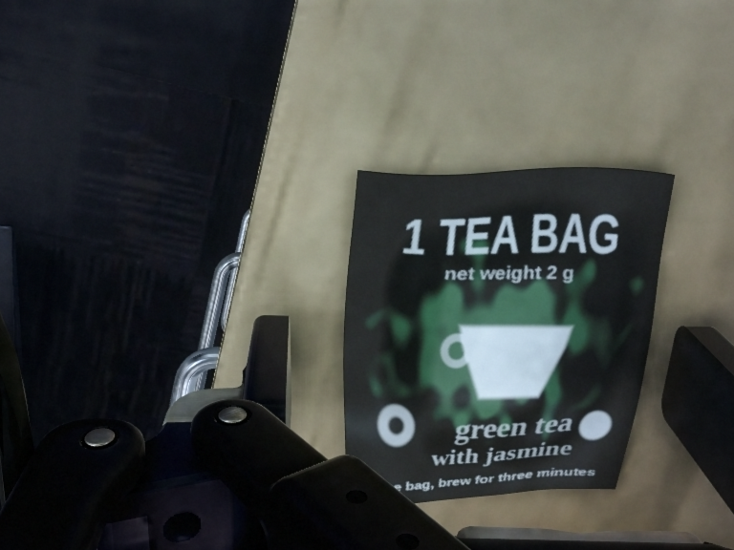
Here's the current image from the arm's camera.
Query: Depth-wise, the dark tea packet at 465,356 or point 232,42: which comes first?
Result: It looks like the dark tea packet at 465,356 is nearer.
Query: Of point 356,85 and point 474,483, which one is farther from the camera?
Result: That's point 474,483.
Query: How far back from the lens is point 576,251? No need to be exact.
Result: The depth is 16 centimeters.
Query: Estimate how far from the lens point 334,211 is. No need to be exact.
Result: 16 centimeters or so.
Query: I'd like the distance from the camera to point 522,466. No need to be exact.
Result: Roughly 17 centimeters.
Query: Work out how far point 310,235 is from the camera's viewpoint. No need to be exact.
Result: Close to 16 centimeters.
